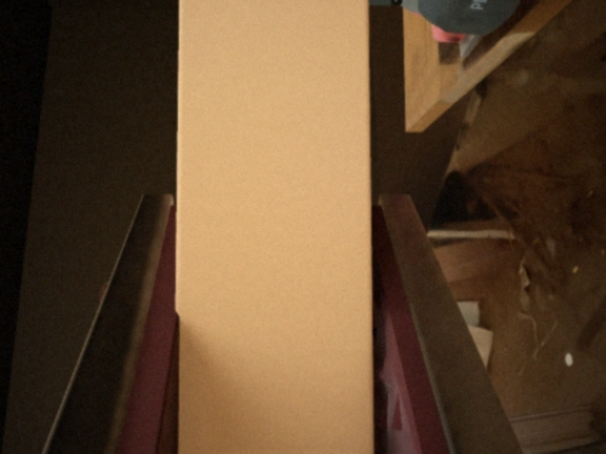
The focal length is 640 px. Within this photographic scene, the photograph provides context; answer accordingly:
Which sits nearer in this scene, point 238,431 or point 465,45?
point 238,431

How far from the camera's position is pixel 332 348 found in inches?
2.36

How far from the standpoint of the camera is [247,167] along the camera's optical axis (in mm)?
61

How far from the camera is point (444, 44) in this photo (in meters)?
0.57

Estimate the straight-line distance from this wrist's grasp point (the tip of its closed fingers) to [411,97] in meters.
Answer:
0.73

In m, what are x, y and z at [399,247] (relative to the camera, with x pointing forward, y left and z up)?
(0.068, -0.010, -0.002)

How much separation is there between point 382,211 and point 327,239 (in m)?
0.02

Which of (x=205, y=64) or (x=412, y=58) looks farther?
(x=412, y=58)

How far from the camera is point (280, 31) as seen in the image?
0.204 ft

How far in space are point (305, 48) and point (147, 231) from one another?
25mm

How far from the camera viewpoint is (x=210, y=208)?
6.0 centimetres

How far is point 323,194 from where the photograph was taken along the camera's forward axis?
0.06 meters

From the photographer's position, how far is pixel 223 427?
0.193 feet

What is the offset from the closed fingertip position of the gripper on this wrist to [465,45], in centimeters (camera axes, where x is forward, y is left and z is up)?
(41.6, -12.7, 14.4)

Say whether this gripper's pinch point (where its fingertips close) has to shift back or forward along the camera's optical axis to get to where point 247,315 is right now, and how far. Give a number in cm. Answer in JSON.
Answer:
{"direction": "back", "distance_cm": 2.2}

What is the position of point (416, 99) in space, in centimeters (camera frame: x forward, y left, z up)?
(75.7, -13.2, 14.9)

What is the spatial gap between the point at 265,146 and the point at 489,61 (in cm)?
52.4

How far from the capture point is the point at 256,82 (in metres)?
0.06

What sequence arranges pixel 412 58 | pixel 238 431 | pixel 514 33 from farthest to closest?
pixel 412 58 > pixel 514 33 > pixel 238 431

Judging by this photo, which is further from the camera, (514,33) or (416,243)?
(514,33)

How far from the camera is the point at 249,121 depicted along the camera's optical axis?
6.1 cm

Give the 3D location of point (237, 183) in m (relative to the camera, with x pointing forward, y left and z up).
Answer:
(0.061, 0.006, 0.004)

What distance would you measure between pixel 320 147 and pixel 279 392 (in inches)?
0.92

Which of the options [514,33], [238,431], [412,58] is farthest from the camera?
[412,58]

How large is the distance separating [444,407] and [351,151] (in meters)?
0.03
